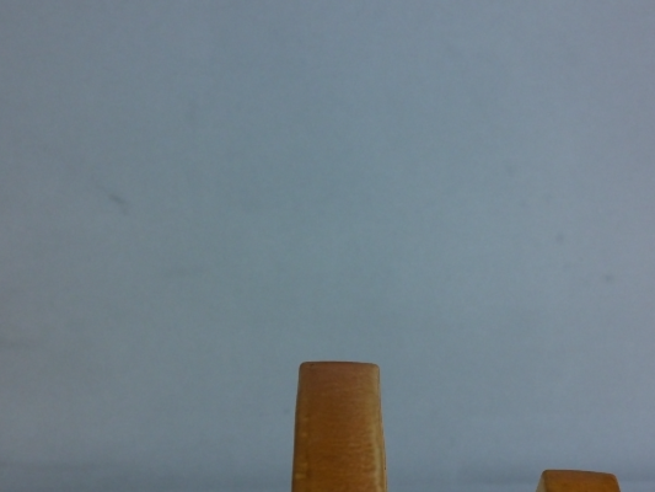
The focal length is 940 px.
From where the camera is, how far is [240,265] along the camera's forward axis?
0.48 m

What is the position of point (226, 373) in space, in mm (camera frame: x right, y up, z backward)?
(-54, -69, -508)

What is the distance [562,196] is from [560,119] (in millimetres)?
39

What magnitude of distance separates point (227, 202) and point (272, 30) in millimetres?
88

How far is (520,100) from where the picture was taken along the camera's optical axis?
449 millimetres

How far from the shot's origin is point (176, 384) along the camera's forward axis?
1.674ft

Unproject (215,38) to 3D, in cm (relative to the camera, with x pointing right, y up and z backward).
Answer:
(-5.2, 9.6, -43.7)

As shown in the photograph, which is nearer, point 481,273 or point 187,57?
point 187,57

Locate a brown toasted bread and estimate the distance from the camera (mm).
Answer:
[332, 412], 194 mm

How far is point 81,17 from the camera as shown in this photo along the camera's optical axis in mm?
433

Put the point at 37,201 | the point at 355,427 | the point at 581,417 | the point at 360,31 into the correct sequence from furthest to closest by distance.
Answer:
the point at 581,417, the point at 37,201, the point at 360,31, the point at 355,427

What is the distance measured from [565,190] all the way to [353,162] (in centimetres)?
10.7

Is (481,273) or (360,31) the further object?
(481,273)

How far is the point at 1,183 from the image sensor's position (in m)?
0.47

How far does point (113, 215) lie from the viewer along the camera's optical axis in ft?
1.55

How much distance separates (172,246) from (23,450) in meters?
0.15

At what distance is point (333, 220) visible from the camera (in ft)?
1.55

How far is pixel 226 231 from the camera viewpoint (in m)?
0.47
